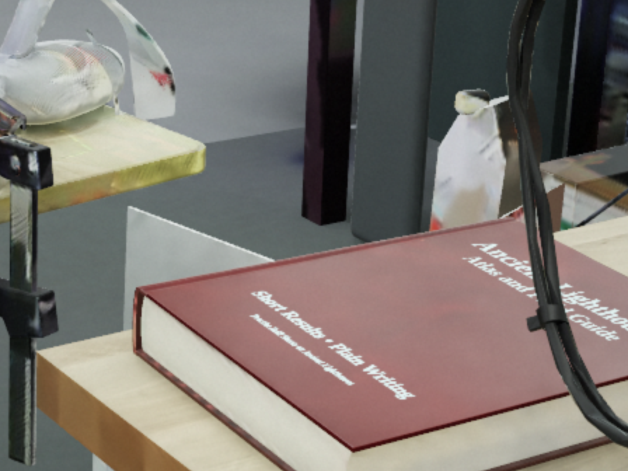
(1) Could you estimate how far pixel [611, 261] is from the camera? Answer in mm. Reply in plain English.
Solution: Its depth is about 1056 millimetres.
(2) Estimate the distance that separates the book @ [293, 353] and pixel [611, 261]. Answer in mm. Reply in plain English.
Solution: They're about 312 millimetres apart.
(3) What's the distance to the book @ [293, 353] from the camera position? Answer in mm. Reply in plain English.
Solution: That's 813 millimetres.
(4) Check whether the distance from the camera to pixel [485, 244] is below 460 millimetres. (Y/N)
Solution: N
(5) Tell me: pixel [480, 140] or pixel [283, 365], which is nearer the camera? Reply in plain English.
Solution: Pixel [283, 365] is closer.
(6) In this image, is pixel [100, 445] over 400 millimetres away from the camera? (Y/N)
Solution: Y
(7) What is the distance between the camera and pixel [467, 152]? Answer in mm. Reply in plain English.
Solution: That's 2259 millimetres.
